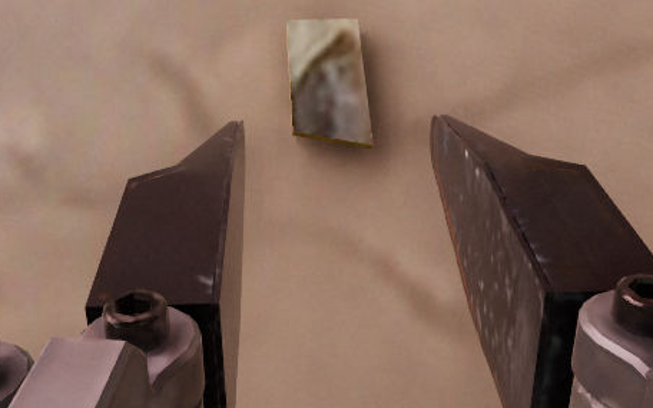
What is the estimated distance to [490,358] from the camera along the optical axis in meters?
0.100

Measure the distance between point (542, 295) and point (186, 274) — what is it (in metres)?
0.032

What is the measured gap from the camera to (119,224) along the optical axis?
0.293 feet

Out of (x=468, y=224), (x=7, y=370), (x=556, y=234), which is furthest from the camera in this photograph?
(x=468, y=224)

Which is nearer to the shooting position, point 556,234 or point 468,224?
point 556,234

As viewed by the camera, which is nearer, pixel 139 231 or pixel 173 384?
pixel 173 384

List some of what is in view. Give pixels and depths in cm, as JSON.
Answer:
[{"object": "small mottled chip", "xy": [337, 68], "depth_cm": 15.8}]

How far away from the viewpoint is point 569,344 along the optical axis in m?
0.081

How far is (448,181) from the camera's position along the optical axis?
0.399 ft

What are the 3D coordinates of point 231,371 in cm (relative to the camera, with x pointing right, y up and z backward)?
(-1.0, -1.7, -9.0)

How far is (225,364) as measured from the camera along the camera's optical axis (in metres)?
0.082

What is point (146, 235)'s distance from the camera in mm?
87

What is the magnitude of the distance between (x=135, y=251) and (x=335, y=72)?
0.081 metres

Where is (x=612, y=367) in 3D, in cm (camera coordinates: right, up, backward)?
(2.2, -1.3, -7.0)

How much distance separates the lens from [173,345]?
6.9 centimetres

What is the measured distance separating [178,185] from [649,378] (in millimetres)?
53

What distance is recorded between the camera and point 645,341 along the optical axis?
0.070m
